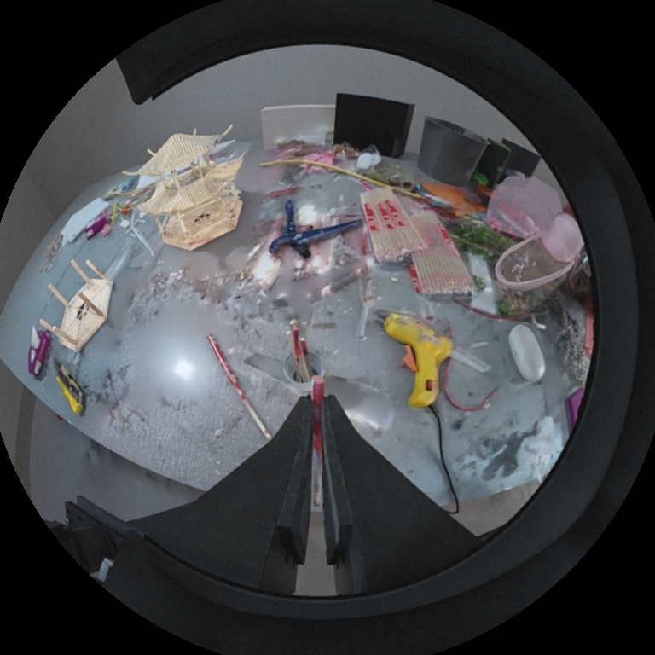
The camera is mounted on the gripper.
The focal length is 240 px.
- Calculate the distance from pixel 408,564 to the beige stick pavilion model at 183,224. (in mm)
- 487 mm
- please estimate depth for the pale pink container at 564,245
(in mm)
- 338 mm
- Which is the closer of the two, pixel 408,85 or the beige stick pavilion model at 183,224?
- the beige stick pavilion model at 183,224
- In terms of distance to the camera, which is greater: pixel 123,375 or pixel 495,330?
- pixel 495,330
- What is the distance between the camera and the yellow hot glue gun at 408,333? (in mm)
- 310 mm
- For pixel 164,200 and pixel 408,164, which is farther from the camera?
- pixel 408,164
